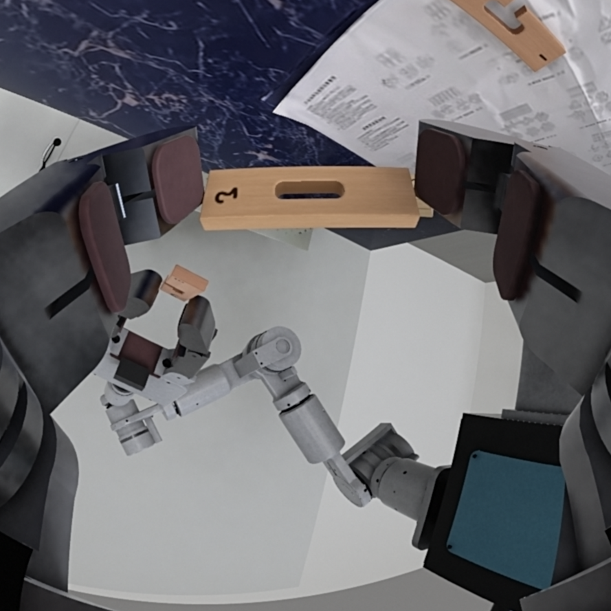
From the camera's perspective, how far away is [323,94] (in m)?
0.24

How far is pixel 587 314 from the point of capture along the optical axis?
5.0 centimetres

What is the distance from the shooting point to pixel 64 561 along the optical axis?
3.3cm

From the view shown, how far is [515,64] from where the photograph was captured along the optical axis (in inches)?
6.28

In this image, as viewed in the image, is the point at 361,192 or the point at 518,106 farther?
the point at 518,106

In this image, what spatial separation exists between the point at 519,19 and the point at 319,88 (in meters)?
0.16

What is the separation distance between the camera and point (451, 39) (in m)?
0.16

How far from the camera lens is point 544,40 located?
0.415 feet

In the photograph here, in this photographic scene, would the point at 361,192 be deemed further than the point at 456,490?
No

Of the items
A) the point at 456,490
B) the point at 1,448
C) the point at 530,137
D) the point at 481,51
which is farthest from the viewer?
the point at 456,490

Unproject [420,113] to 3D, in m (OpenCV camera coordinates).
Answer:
(0.092, -0.151, 0.237)

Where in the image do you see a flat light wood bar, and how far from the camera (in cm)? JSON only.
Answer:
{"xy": [182, 287], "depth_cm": 26.9}

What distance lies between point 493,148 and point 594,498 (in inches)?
3.97

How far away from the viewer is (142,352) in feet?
1.34

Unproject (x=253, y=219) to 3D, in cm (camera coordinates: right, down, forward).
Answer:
(-2.1, -3.4, 13.7)

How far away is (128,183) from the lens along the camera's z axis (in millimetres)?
100

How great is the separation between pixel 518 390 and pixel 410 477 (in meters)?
0.27

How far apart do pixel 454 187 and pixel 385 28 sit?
0.14 meters
